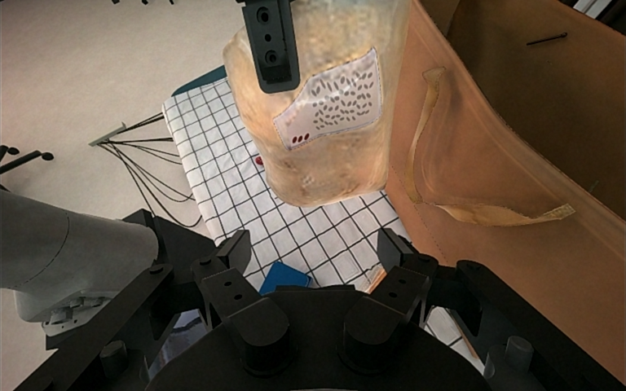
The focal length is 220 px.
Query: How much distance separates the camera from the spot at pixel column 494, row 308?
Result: 73 millimetres.
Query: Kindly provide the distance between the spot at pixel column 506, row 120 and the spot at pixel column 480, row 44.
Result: 103 millimetres.
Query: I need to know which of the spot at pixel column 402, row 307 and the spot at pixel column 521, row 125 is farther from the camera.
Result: The spot at pixel column 521, row 125.
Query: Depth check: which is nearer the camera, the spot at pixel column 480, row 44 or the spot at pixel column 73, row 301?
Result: The spot at pixel column 480, row 44.
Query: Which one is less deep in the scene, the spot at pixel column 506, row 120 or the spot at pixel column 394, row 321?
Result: The spot at pixel column 394, row 321.
